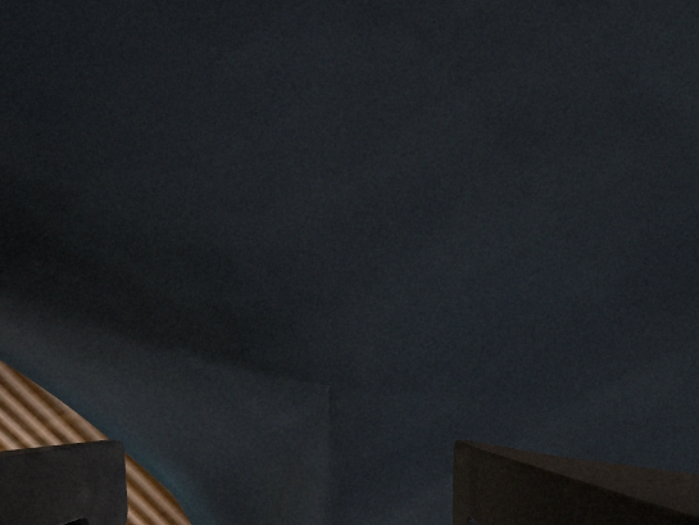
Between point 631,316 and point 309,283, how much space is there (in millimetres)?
68

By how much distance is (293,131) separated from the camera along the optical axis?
127mm

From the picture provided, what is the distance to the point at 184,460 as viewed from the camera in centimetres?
18.7

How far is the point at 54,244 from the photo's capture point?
143mm

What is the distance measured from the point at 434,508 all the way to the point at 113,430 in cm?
9.5

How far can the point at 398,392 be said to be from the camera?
0.151m

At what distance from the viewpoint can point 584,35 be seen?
112 millimetres

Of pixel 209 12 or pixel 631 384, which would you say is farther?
pixel 631 384

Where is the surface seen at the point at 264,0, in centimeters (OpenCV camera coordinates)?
(-1.5, -4.7, 11.8)

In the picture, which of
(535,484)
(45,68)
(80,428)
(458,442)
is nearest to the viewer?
(535,484)

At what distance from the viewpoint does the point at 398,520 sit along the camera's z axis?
0.564ft

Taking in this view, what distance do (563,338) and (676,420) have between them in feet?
0.125

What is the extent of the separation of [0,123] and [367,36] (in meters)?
0.075

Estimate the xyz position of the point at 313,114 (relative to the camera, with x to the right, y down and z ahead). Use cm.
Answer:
(-0.7, -2.8, 12.5)

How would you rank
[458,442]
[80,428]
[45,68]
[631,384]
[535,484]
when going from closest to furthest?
1. [535,484]
2. [458,442]
3. [45,68]
4. [631,384]
5. [80,428]

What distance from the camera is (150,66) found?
125mm

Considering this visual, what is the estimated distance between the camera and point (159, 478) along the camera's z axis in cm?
20.4

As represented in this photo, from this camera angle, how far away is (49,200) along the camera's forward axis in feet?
0.454

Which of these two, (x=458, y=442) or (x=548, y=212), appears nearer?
(x=458, y=442)

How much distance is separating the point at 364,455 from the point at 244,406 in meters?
0.031

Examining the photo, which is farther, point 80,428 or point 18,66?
point 80,428

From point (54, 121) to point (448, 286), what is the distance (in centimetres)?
8.5

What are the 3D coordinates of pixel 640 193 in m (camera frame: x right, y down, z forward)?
(0.055, -0.013, 0.124)
